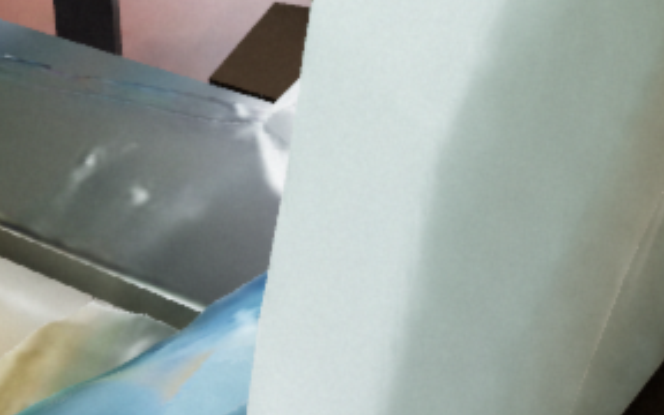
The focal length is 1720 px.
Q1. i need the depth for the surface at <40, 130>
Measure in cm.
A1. 37.9 cm

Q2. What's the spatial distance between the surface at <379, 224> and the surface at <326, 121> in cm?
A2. 1.4 cm

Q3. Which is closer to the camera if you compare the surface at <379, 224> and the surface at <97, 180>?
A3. The surface at <379, 224>

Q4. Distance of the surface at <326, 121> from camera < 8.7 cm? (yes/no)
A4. No

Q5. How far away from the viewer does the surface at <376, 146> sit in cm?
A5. 20.8 cm

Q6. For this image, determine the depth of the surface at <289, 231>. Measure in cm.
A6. 21.0 cm

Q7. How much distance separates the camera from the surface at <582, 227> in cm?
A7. 23.2 cm

